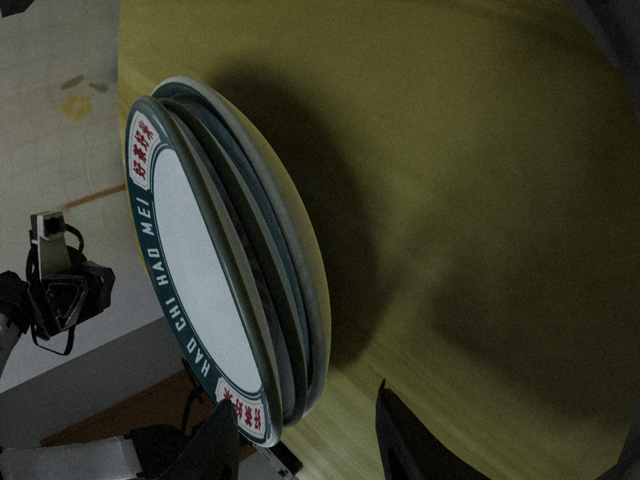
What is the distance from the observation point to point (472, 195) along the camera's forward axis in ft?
0.300

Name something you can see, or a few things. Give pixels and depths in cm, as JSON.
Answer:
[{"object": "green rimmed white plate", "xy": [166, 210], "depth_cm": 18.2}]

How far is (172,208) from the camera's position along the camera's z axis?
0.565 ft

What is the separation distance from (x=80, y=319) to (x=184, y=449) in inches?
7.48

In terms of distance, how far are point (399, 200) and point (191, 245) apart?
0.113 metres

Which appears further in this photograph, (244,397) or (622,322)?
(244,397)

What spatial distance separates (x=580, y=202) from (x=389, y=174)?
67 millimetres

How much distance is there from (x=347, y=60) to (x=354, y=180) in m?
0.048

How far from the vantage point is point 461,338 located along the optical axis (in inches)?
4.34

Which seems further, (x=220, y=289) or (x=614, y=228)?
(x=220, y=289)

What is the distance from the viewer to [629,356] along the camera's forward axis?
0.200ft

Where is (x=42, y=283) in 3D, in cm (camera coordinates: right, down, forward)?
(-30.4, 4.8, 24.9)

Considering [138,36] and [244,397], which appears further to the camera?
[138,36]

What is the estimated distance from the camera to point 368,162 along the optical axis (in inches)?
4.58

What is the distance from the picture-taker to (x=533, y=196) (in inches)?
3.02

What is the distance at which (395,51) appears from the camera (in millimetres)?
91

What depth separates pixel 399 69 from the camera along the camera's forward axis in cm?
9.3

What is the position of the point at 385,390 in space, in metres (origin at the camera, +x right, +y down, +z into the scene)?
(0.021, 0.048, 0.091)
